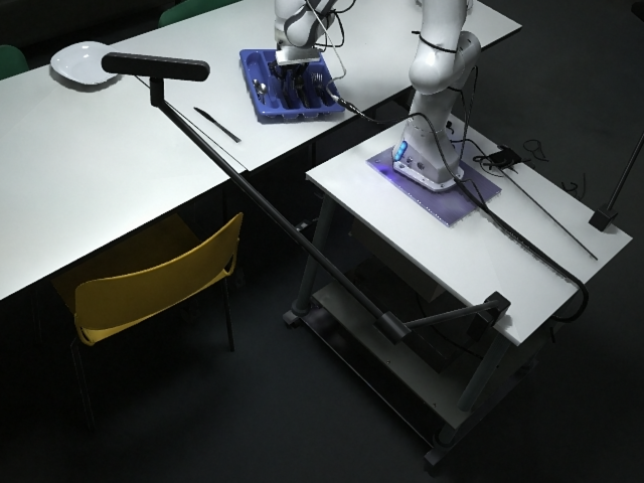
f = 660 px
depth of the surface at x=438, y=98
around 1.80 meters

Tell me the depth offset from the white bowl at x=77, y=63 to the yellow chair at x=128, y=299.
around -0.48 meters

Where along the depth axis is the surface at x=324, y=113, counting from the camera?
around 2.13 meters

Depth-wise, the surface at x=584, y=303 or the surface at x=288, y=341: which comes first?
the surface at x=584, y=303

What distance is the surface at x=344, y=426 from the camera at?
around 2.23 meters

